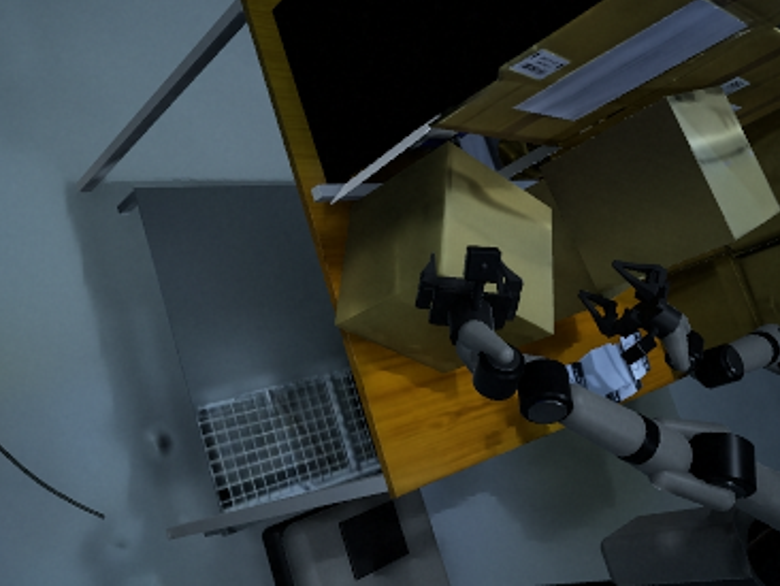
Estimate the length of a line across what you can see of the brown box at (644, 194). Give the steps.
Actual span ~ 35.1 cm
Edge pixels: (569, 231), (749, 145)
Span in pixels = sqrt((749 - 569)**2 + (231 - 145)**2) = 199 px
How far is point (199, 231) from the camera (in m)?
2.15
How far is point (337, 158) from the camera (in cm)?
137.7
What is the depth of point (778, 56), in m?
1.34
